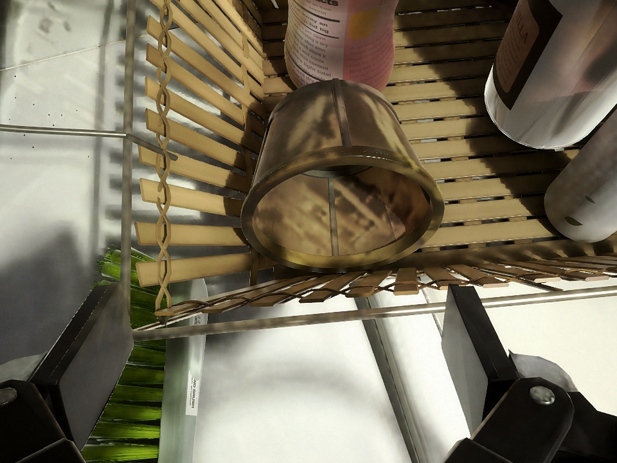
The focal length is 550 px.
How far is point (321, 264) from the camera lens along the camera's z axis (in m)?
0.28

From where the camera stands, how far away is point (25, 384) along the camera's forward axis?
107mm

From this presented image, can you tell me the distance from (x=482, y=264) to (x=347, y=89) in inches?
4.65

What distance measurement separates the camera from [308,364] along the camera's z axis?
0.30m

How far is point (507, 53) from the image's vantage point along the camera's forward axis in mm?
280

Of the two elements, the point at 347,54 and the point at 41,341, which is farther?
the point at 41,341

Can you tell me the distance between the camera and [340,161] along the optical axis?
21.8 centimetres

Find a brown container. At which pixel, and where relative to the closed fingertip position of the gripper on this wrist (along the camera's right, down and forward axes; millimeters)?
(328,155), offset (14, -46, 57)

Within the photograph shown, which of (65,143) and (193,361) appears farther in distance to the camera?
(65,143)

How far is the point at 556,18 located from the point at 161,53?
17.5 cm

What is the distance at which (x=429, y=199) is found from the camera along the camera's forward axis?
0.837 feet

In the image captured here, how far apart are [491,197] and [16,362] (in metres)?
0.26

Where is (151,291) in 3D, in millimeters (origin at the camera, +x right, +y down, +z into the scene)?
(-86, 33, 305)

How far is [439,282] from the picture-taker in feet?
0.72

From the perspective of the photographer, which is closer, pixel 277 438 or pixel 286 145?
pixel 286 145

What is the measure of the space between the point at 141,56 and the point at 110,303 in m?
0.28

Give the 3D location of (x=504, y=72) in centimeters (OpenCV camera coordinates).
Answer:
(10.2, -8.3, 28.7)

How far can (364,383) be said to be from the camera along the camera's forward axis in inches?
11.72
